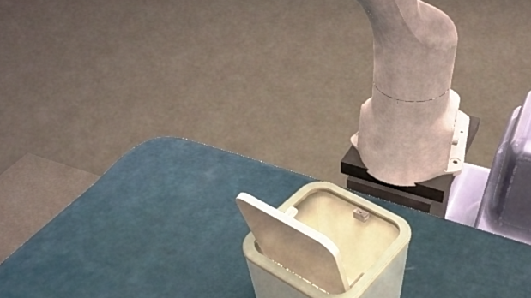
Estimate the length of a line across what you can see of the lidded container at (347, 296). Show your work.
Actual size: about 16.3 cm
Edge pixels: (254, 292), (403, 269)
Apparent size = sqrt((403 - 254)^2 + (292 - 269)^2) = 151 px
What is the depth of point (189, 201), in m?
0.879
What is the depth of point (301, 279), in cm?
55.8
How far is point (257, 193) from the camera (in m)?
0.890
